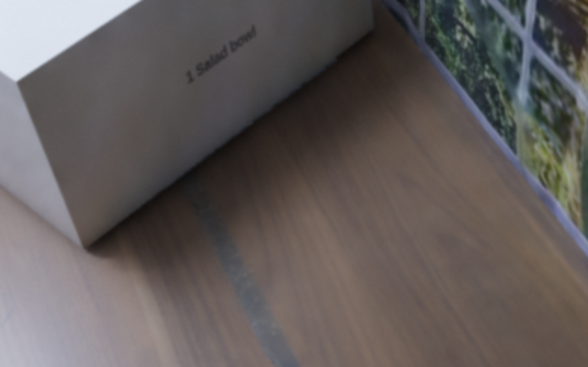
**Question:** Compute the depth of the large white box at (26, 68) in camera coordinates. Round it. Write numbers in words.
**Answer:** eighty-six centimetres

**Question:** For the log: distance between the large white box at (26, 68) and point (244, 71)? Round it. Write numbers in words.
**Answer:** twenty-four centimetres

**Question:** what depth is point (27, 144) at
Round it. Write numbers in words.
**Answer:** ninety-two centimetres

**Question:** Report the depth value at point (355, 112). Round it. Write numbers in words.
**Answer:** one hundred seven centimetres

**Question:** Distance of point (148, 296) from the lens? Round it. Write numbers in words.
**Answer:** ninety-four centimetres

